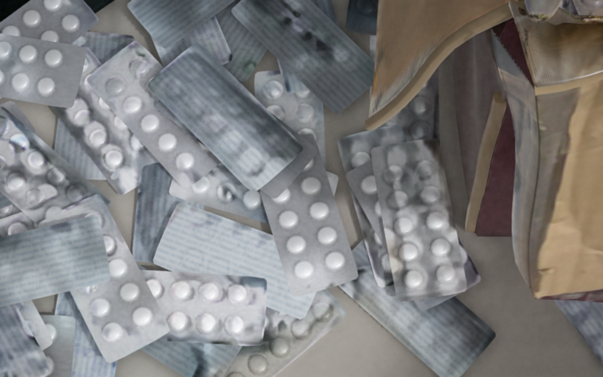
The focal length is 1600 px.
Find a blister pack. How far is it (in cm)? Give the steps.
Position in the image: (46, 248)
Opposite edges: (41, 227), (57, 293)
Apparent size = √((57 - 41)² + (293 - 227)²) = 68 px
Real size ≈ 3.4 cm
Distance from the camera = focal length × real size / apparent size = 1600 × 3.4 / 68 = 80.0 cm
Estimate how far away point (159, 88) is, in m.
0.80
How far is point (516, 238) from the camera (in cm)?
58.8
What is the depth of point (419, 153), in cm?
79.0
